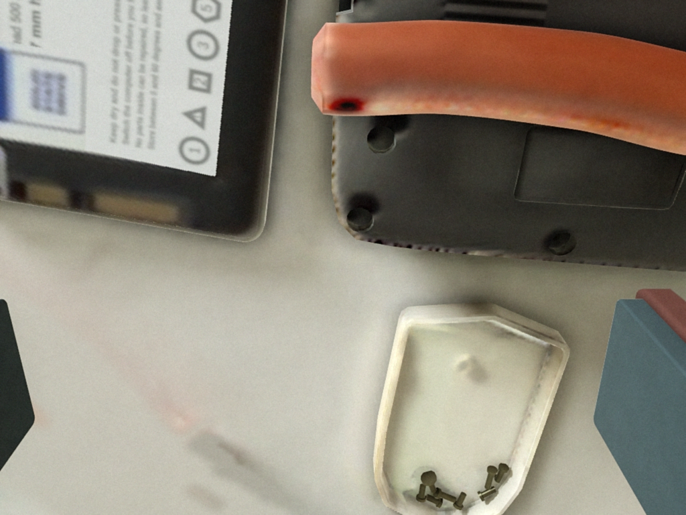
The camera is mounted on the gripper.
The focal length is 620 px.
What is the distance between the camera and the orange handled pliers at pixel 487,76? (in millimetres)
~88 millimeters
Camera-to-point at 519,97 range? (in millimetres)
~89 millimeters
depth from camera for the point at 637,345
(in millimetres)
~73 millimeters
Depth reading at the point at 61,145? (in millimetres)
~133 millimeters
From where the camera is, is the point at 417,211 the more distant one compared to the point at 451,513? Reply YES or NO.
NO
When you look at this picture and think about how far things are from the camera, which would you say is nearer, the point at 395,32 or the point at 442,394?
The point at 395,32
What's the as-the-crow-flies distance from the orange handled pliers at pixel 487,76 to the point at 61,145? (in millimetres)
~92 millimeters
